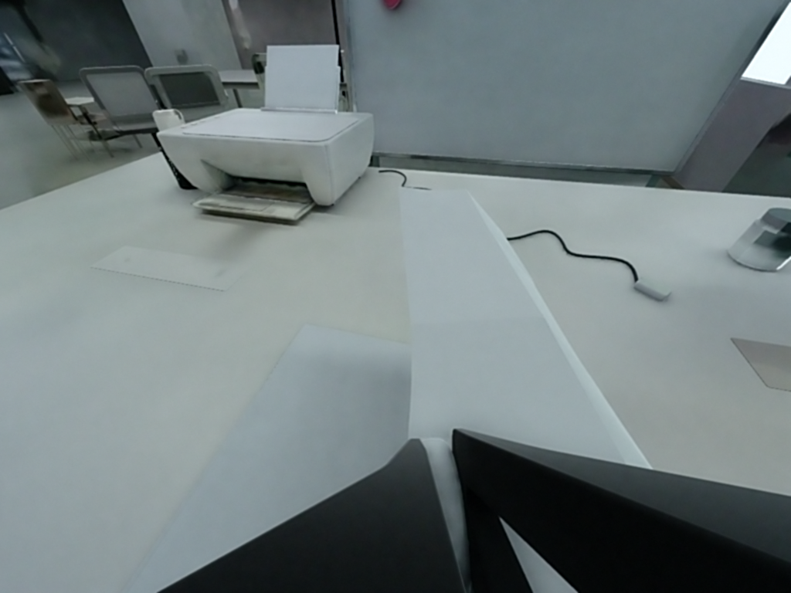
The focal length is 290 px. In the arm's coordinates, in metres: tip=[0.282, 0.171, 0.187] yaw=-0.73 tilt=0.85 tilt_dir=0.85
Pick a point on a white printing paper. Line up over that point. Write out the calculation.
White printing paper: pixel (124, 591)
Where the gripper would land: (413, 556)
Gap right in the image ~ -0.218 m
Gap up in the image ~ -0.018 m
Image right, in the arm's axes = (cos(yaw), sin(yaw)) = (cos(-0.73), sin(-0.73)) = (0.745, -0.667)
Image up, in the arm's axes = (-sin(yaw), cos(yaw)) = (0.667, 0.745)
Move = gap right * image right + gap up * image up = -0.218 * (0.745, -0.667) + (-0.018) * (0.667, 0.745) = (-0.174, 0.132) m
Goal = tip + move = (0.282, 0.171) + (-0.174, 0.132) = (0.108, 0.303) m
Length of the move = sqrt((-0.174)**2 + 0.132**2) = 0.218 m
Lined up already (within 0.02 m)? 0.218 >= 0.02, so no
